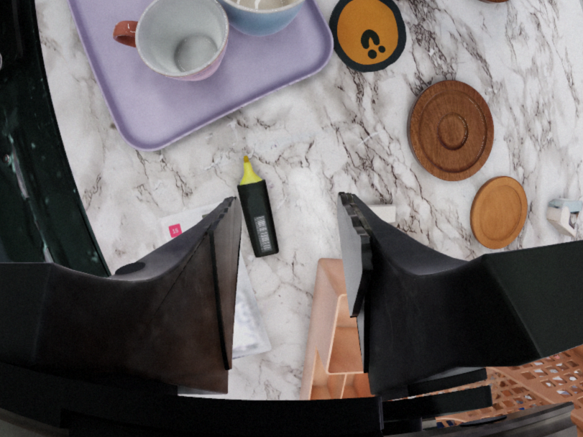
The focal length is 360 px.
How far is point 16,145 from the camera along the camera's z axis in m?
0.30

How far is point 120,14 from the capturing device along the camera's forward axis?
28.9 cm

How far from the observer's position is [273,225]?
346mm

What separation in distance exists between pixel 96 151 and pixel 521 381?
1.586 ft

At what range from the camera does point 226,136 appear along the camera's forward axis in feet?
1.09

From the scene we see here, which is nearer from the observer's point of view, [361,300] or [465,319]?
[465,319]

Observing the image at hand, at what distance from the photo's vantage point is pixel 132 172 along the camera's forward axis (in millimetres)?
329

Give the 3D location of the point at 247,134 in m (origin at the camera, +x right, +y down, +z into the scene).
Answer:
(-0.042, -0.080, 0.335)

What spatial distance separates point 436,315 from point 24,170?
412mm

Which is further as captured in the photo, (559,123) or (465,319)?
(559,123)

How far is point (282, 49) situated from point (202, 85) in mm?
84

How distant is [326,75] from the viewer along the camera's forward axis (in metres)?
0.33

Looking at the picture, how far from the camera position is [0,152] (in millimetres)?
303

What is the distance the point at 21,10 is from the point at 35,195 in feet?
0.68

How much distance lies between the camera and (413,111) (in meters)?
0.34

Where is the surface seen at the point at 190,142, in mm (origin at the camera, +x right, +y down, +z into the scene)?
(-97, -72, 330)

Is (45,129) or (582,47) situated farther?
(582,47)
